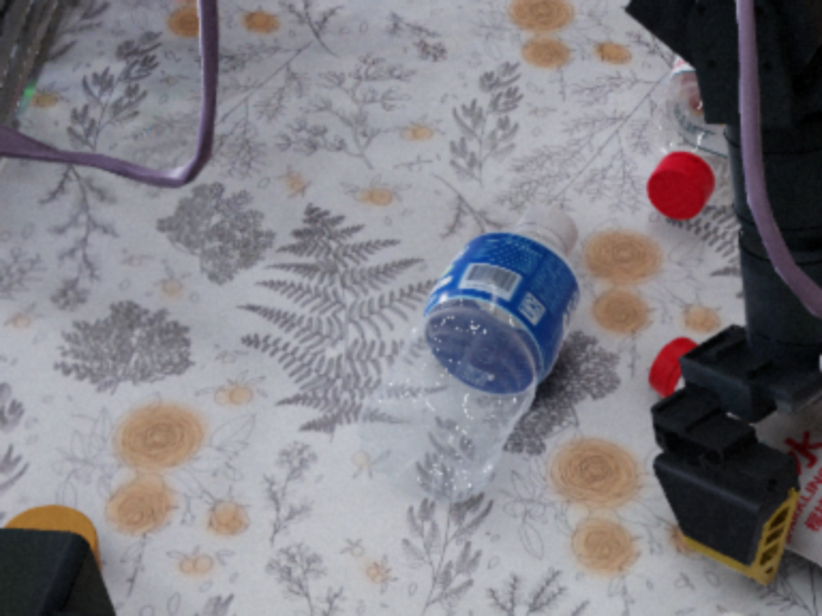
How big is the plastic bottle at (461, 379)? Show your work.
Physical size ≈ 13.5 cm
Edges: (399, 489), (544, 235)
Apparent size = √((544 − 399)² + (489 − 235)²) = 292 px
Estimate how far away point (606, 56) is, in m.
1.044
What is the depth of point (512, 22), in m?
1.062
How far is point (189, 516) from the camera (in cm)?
77.7
